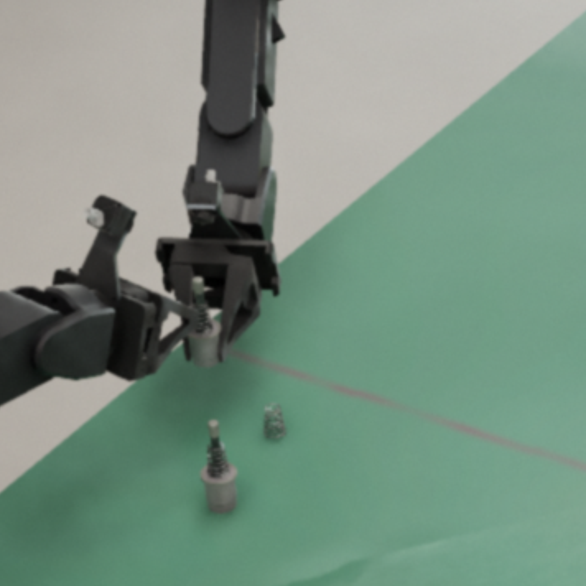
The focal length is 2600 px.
Q: Which of these is closer to the viewer: the cylinder seen at (203,348) or point (394,172)?
A: The cylinder seen at (203,348).
Q: Could you check if point (504,432) is closer to the camera than 10 feet? Write 1 for yes and 0 for no.
A: 1
Q: How much distance separates the camera from point (417,387)? (in feet) Say it as you would aloud.
A: Seven feet.
Q: Is it more than 3 feet from the camera to point (542,349)? Write 1 for yes and 0 for no.
A: 1
Q: Give me the range from the camera to point (241,502). (in feet) Say it as you would aloud.
A: Seven feet.
Q: From the camera, how far is point (349,400)? (in feet) Say it as you would aloud.
A: Seven feet.
